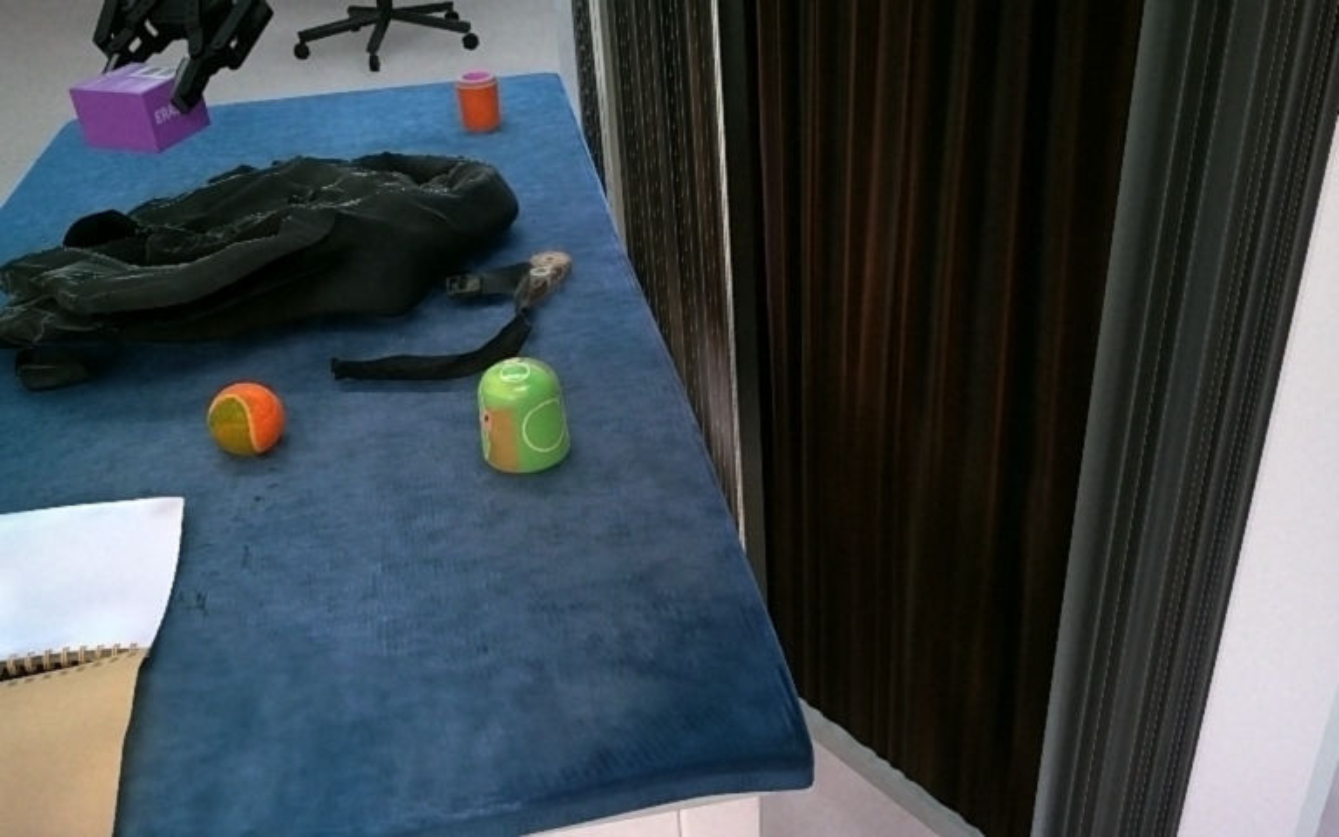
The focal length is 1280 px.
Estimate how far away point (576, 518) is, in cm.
76.0
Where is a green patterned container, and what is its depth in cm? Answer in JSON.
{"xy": [537, 435], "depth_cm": 79.3}
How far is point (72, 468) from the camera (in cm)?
84.1
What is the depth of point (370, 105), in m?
1.50
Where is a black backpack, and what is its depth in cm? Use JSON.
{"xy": [386, 255], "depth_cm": 96.8}
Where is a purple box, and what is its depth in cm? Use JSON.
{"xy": [107, 98], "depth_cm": 91.1}
